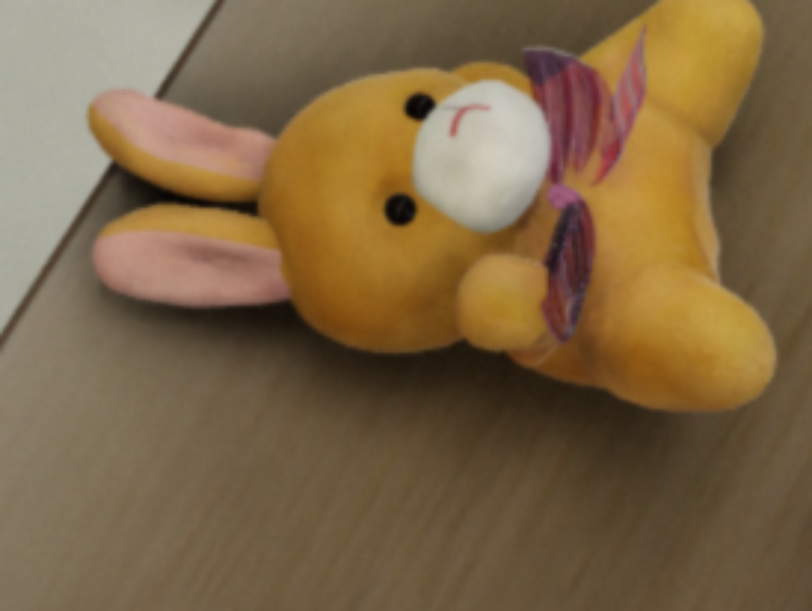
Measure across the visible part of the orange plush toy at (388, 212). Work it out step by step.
Physical size ≈ 7.5 cm
Opposite edges: (104, 225), (708, 198)
Size in the image = √((708 − 104)² + (225 − 198)²) = 605 px
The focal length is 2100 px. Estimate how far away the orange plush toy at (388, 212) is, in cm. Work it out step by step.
Depth = focal length × physical size / size in the image = 2100 × 7.5 / 605 = 26.0 cm
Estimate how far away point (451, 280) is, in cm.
24.9
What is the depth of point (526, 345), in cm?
24.5
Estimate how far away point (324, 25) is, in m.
0.280
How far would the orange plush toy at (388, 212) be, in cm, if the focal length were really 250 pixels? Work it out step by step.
Depth = focal length × physical size / size in the image = 250 × 7.5 / 605 = 3.1 cm
